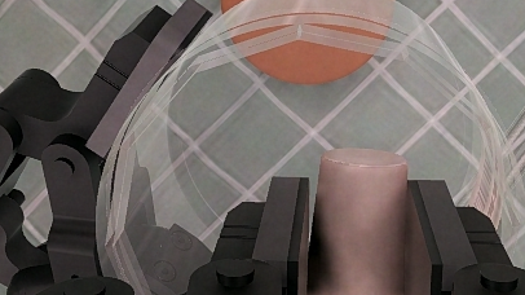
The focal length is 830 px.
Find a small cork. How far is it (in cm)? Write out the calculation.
Pixel: (353, 205)
Endpoints: (311, 231), (405, 233)
Apparent span = sqrt((405 - 311)^2 + (233 - 231)^2) = 94 px
Real span ≈ 1.7 cm
Distance = focal length * real span / apparent span = 830 * 1.7 / 94 = 15.0 cm
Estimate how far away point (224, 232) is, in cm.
13.5
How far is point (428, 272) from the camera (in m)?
0.119
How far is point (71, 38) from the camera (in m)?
0.412
